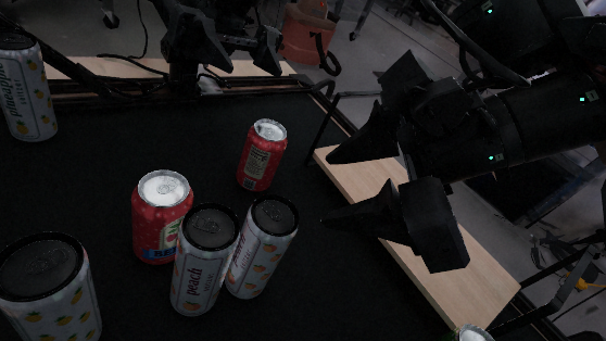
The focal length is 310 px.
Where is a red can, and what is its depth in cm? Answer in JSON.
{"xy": [274, 142], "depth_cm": 47.2}
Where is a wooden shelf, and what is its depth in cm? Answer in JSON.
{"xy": [467, 289], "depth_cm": 48.9}
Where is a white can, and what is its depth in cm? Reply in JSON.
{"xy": [260, 242], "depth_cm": 31.5}
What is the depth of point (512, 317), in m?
0.536
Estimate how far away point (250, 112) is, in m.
0.717
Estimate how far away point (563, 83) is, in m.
0.200
